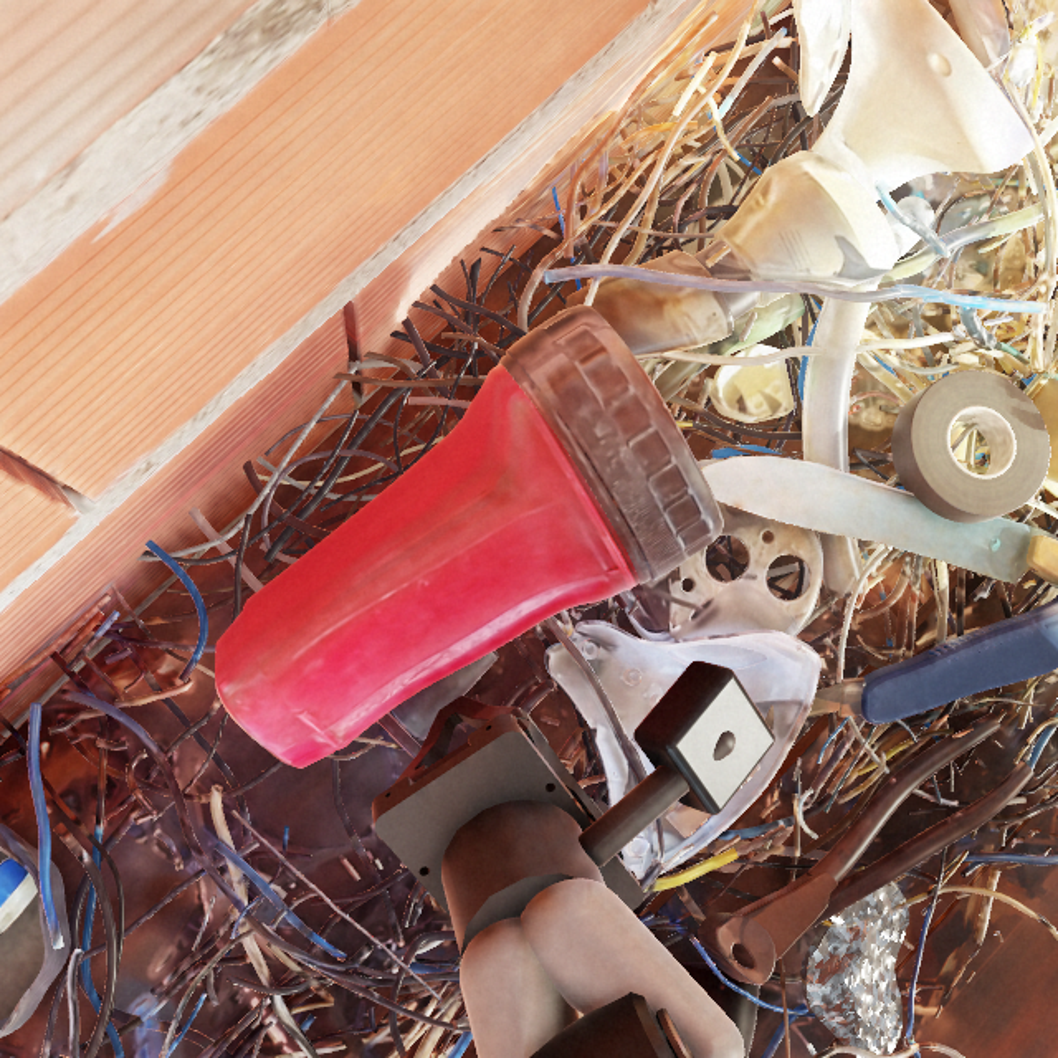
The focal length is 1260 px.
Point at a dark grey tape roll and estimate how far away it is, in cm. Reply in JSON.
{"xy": [994, 409], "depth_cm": 60.8}
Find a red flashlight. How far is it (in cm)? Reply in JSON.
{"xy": [557, 473], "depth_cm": 49.1}
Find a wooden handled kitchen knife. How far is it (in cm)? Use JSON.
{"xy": [781, 493], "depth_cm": 59.9}
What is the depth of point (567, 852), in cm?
44.7
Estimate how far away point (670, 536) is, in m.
0.509
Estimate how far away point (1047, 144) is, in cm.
69.3
